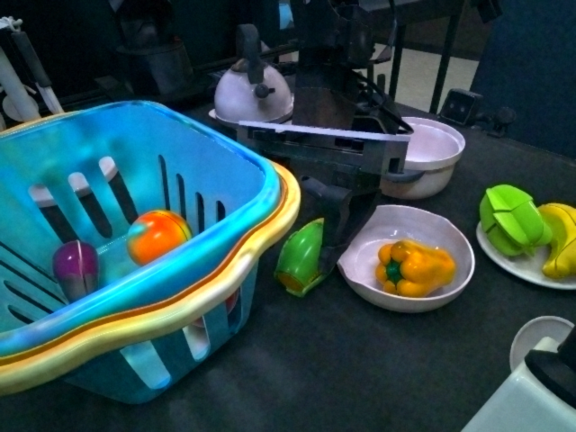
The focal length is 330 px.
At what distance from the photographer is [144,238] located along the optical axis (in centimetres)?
27.5

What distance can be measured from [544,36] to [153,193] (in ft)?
3.10

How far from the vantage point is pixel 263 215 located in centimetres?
17.6

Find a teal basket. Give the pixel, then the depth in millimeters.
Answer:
[147,321], 125 millimeters

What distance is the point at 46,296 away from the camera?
0.833 feet

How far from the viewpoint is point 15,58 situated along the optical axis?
640mm

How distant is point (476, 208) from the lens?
14.42 inches

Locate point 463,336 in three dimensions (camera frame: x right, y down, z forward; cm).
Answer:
(13.5, 9.2, 25.0)

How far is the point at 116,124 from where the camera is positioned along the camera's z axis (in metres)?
0.32

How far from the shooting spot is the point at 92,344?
0.12 m

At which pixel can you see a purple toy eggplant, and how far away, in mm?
[82, 257], 293 mm

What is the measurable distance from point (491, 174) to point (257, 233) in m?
0.38

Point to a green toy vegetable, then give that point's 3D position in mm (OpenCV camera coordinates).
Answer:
(507, 239), at (199, 22, 295)

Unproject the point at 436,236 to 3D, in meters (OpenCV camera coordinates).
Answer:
(0.144, 0.020, 0.314)

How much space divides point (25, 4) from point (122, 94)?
0.767 ft

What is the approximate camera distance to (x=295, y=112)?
0.26m

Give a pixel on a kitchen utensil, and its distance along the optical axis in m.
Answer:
(32, 63), 0.373 m

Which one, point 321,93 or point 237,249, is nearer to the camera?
point 237,249

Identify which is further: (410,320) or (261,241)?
(410,320)

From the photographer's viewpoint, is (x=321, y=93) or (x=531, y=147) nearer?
(x=321, y=93)

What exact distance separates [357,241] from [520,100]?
2.655 ft

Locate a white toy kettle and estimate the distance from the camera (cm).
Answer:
(272,94), 46.4 cm

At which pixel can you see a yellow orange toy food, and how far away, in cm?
(422, 274), 24.1 cm
